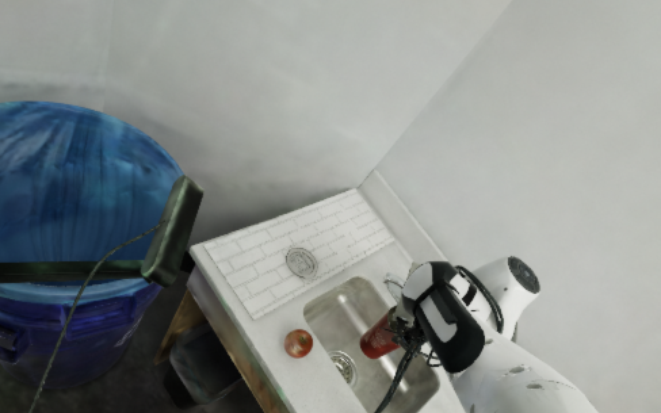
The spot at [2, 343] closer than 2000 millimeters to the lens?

Yes

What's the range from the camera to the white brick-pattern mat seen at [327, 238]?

Approx. 1198 millimeters

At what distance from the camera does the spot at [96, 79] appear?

Approx. 1226 millimeters

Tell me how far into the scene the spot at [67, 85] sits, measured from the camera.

Approx. 1184 millimeters

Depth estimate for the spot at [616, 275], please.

Approx. 953 millimeters

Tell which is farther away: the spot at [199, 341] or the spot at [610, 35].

The spot at [199, 341]

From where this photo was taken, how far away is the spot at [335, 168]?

Approx. 1378 millimeters

